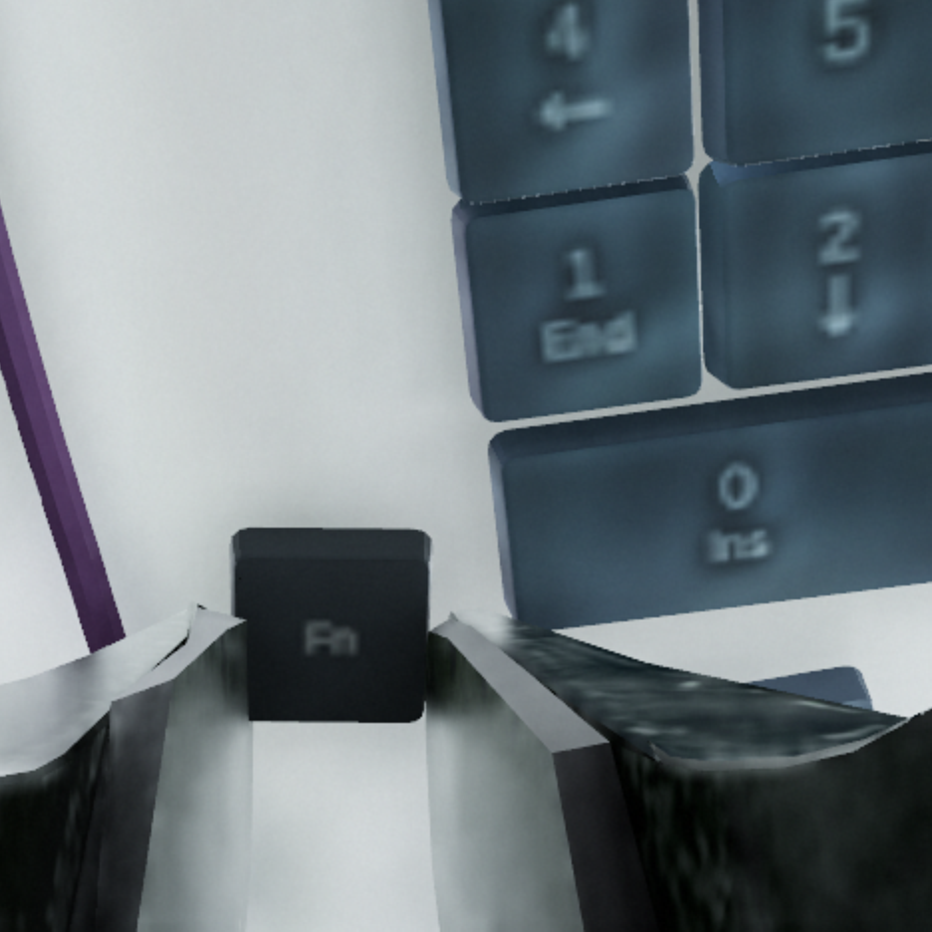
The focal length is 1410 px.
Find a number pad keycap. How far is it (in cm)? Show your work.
Position in the image: (877, 445)
Endpoints: (714, 401), (741, 607)
Size in the image = sqrt((741 - 714)**2 + (607 - 401)**2) = 208 px
Physical size ~ 1.6 cm
Distance = focal length * physical size / size in the image = 1410 * 1.6 / 208 = 10.8 cm
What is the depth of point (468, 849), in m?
0.083
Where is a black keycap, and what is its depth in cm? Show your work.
Position in the image: (357, 630)
Endpoints: (331, 528), (331, 722)
Size in the image = 722 - 528 = 194 px
Physical size ~ 1.6 cm
Distance = focal length * physical size / size in the image = 1410 * 1.6 / 194 = 11.6 cm
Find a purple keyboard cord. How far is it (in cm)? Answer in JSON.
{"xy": [0, 319], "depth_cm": 10.1}
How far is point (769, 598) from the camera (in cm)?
10.6
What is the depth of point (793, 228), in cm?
9.5
